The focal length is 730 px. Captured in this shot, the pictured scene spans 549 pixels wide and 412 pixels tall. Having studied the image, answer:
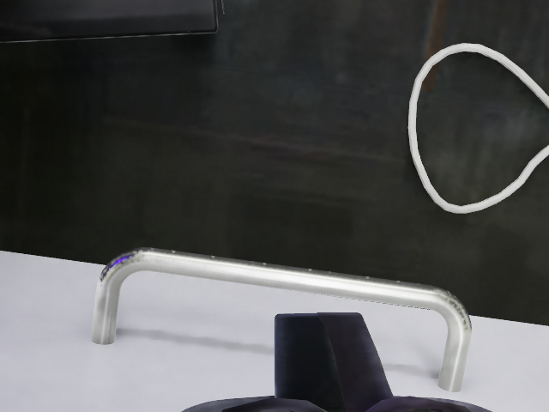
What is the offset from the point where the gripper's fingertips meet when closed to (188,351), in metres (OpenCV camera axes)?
(-0.031, 0.017, 0.103)

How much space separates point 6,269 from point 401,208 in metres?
0.735

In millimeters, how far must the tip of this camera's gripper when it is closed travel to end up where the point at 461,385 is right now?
115

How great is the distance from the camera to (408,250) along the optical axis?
37.83 inches

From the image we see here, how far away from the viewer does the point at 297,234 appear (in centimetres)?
95.7

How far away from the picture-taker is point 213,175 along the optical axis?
37.16 inches

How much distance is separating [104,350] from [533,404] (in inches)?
4.83

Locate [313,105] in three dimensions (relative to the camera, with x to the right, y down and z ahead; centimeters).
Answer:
(4.9, -12.7, 92.8)

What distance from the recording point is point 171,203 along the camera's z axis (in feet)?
3.118

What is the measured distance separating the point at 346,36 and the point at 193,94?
20.5 cm

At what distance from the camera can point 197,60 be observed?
0.918 m

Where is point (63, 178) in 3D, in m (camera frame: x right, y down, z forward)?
(-0.272, -0.036, 0.945)

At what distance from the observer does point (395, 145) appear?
3.073 feet

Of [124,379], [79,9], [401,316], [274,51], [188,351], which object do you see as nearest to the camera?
[124,379]

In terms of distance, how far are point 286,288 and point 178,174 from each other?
29.53 inches

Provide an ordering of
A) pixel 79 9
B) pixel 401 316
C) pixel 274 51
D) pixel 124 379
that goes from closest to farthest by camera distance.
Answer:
pixel 124 379, pixel 401 316, pixel 79 9, pixel 274 51

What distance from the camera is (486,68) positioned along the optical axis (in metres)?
0.919

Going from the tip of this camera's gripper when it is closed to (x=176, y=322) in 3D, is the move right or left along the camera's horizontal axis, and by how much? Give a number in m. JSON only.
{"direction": "left", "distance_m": 0.038}

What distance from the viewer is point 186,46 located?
0.915 m

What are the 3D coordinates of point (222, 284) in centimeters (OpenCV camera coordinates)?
(-2.0, 3.0, 28.4)

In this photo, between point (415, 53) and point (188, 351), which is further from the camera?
point (415, 53)

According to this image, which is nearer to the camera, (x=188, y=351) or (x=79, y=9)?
(x=188, y=351)

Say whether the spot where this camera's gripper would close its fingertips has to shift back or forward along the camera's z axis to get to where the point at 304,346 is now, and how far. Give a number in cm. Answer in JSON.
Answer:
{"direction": "back", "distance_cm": 1.9}

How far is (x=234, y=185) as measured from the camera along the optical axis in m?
0.946

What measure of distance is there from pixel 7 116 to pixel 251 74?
0.315 m

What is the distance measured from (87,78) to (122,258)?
2.501 ft

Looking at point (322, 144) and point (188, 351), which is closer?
point (188, 351)
